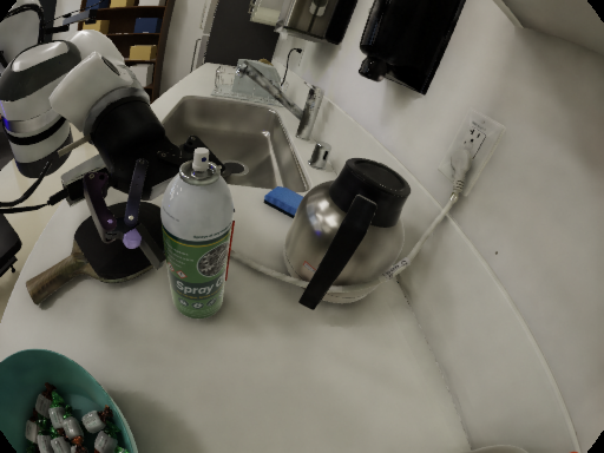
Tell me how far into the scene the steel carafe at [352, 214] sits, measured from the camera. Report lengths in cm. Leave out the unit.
23.1
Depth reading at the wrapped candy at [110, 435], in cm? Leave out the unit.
12.0
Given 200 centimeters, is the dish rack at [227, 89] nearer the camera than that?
yes
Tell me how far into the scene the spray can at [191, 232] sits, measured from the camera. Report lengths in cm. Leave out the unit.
17.7
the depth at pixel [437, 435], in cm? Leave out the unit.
21.2
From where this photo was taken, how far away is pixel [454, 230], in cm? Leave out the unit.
31.5
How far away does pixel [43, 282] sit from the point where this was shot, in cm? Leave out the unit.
18.4
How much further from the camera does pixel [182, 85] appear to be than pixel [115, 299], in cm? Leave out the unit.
78.9
